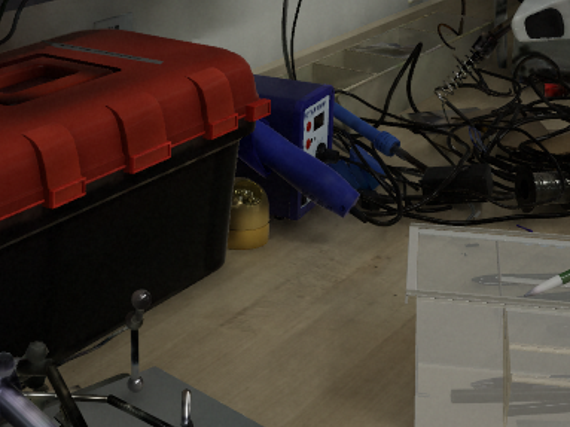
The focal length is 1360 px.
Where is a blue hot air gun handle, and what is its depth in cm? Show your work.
Position in the image: (328, 183)
Edge pixels: (254, 136), (365, 216)
Size in pixels = sqrt((365 - 254)^2 + (216 - 136)^2) = 137 px
Actual size ≈ 14.3 cm
Distance from the camera = focal length * actual size / size in pixels = 1360 * 14.3 / 137 = 142.0 cm
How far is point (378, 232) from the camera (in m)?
1.477
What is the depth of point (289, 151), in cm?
142.3
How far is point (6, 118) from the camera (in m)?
1.093
